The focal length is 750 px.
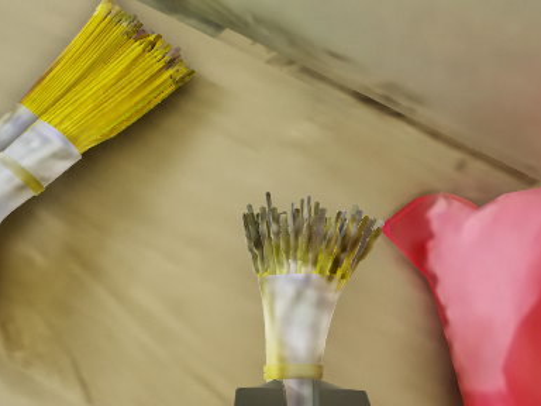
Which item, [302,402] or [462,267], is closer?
[302,402]

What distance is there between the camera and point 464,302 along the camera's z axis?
27.4cm

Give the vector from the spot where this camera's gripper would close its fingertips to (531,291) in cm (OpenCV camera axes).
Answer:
(7.5, -2.6, 1.1)

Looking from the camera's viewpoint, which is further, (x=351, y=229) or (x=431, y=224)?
(x=431, y=224)

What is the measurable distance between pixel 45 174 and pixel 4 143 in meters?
0.025

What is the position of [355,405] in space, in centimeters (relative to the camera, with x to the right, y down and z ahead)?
(2.0, 4.8, 17.9)

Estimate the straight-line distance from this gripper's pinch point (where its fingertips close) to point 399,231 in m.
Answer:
0.093

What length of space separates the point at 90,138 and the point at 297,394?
0.434 ft

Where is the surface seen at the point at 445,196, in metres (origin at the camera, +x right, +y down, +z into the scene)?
(0.069, -0.002, 0.297)

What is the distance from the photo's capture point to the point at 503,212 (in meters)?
0.269

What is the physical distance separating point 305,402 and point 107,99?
0.142 m

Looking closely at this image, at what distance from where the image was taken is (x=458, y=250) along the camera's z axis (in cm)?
27.9

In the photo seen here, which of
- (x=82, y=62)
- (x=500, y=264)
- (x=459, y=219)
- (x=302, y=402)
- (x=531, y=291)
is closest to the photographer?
(x=302, y=402)

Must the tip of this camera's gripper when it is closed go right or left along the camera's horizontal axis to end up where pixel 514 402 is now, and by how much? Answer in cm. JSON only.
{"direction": "right", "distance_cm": 7.2}

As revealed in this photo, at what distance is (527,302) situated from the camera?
238 mm

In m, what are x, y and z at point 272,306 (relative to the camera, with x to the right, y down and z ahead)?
(0.001, 0.031, 0.223)

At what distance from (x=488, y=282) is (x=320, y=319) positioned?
75 millimetres

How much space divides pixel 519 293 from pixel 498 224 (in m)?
0.032

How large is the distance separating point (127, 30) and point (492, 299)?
18.1cm

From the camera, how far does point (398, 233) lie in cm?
29.8

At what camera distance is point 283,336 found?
0.220 meters

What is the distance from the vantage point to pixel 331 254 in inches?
8.69

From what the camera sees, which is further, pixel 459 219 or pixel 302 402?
pixel 459 219

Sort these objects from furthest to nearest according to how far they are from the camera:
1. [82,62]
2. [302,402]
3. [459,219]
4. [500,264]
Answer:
[82,62]
[459,219]
[500,264]
[302,402]

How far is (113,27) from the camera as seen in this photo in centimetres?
31.3

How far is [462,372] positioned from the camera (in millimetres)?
273
